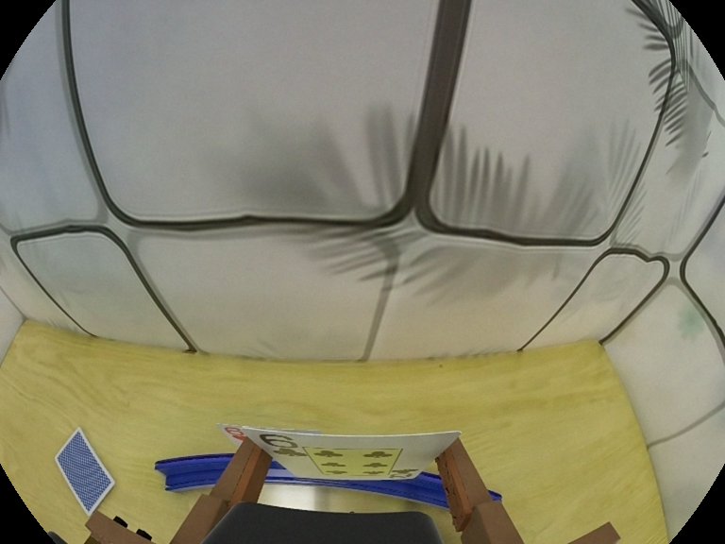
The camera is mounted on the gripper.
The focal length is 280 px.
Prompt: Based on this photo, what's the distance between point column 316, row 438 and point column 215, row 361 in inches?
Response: Close to 10.2 inches.

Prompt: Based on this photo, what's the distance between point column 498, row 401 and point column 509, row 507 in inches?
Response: Close to 4.8 inches.

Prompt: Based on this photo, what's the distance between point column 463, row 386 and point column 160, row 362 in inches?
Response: Close to 13.6 inches.

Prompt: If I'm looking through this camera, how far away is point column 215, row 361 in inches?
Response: 10.7 inches or so.

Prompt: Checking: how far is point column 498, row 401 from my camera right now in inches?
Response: Close to 10.5 inches.

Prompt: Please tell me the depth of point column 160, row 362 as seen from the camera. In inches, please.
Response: Approximately 10.0 inches.

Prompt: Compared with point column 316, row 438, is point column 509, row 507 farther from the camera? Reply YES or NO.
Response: YES

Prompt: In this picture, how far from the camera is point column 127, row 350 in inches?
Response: 10.0 inches, roughly.

